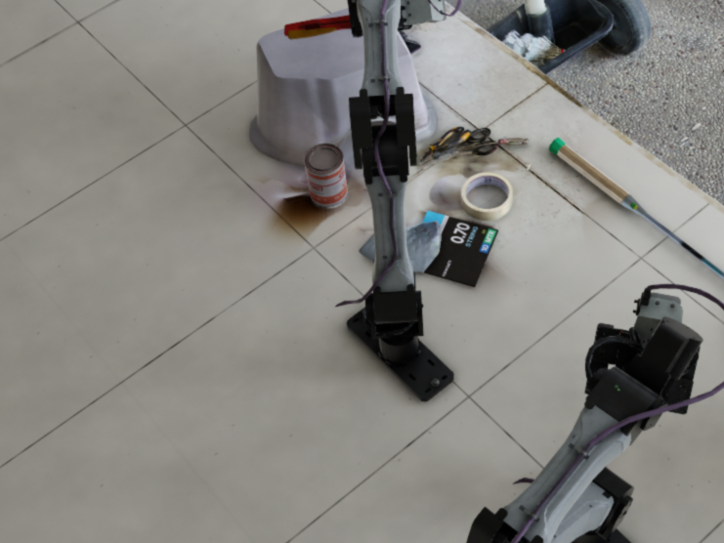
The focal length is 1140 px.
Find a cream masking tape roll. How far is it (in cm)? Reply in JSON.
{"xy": [482, 180], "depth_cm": 205.7}
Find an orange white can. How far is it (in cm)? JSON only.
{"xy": [328, 193], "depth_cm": 202.2}
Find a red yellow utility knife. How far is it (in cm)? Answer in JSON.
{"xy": [295, 32], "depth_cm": 195.6}
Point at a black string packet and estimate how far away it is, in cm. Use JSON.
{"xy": [463, 258], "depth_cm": 196.9}
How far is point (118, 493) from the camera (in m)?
1.75
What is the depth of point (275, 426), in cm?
180.5
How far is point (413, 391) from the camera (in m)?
1.81
